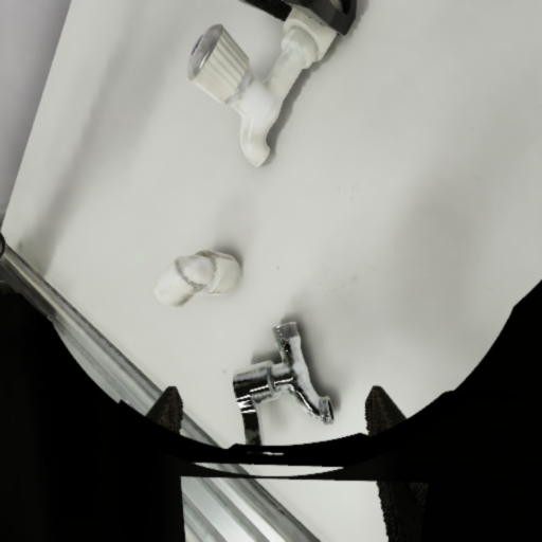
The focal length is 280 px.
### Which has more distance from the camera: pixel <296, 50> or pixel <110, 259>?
Pixel <110, 259>

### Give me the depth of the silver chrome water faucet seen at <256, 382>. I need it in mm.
About 204 millimeters

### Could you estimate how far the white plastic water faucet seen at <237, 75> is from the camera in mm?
About 191 millimeters

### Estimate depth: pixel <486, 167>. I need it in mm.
About 176 millimeters

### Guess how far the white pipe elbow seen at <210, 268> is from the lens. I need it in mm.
About 222 millimeters

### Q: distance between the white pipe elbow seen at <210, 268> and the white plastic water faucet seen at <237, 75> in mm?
About 138 millimeters

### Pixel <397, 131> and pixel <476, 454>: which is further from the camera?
Pixel <397, 131>

